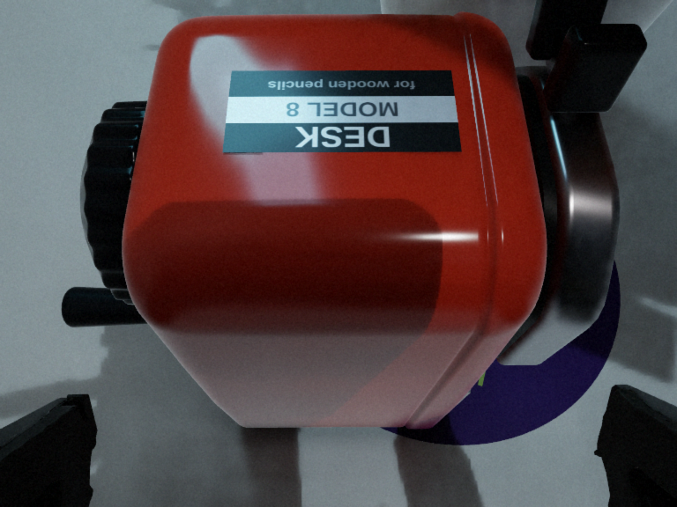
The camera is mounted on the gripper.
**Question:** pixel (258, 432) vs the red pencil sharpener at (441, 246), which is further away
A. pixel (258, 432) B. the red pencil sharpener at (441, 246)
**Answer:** A.

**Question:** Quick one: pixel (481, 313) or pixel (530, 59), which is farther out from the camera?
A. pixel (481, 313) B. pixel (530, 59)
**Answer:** B.

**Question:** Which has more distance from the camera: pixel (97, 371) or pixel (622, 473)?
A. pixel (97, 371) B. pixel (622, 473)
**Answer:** A.

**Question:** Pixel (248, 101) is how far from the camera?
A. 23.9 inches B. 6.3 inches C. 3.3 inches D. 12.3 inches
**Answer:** C.

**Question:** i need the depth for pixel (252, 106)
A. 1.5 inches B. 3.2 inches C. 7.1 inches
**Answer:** B.

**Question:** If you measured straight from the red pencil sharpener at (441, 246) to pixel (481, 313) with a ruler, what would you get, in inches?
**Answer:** 0.5 inches.

